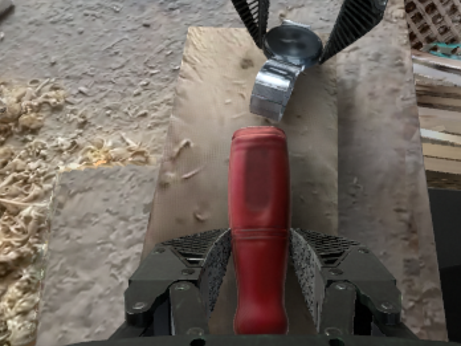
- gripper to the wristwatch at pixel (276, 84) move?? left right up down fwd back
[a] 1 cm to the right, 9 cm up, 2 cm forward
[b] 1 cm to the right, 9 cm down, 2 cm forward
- [a] 1 cm to the right, 9 cm up, 2 cm forward
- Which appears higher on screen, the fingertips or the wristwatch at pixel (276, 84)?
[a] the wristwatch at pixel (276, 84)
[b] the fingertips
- [a] the wristwatch at pixel (276, 84)
